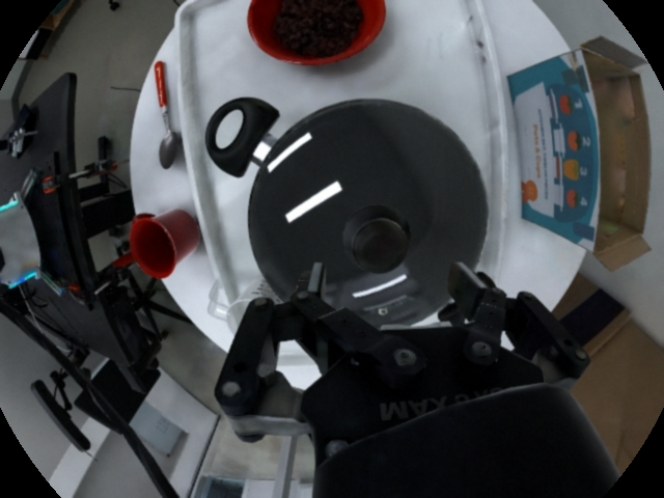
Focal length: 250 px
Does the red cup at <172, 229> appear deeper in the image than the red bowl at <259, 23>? yep
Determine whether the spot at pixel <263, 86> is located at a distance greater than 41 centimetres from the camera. nope
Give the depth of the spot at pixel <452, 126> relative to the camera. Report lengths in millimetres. Somewhere near 291 millimetres.
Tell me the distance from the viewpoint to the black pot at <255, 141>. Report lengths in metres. About 0.22 metres from the camera.
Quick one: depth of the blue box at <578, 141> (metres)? The blue box at <578, 141> sits about 0.17 metres away.
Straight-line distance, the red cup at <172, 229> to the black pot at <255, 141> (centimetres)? 18 centimetres or so.
